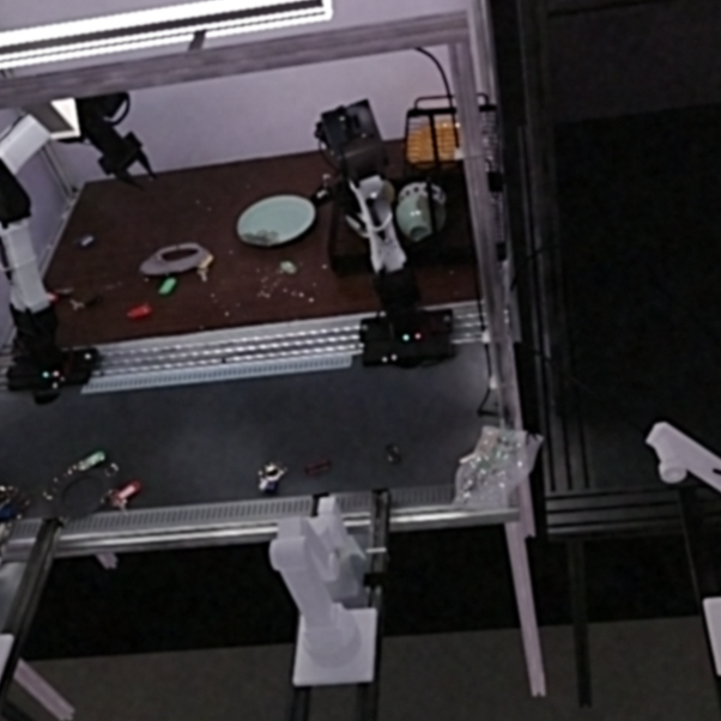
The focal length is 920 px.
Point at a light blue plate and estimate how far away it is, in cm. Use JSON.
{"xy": [298, 214], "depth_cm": 228.3}
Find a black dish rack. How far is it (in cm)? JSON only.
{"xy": [436, 256], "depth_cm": 205.0}
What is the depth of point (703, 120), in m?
2.290
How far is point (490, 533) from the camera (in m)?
2.520
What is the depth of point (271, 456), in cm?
177.9
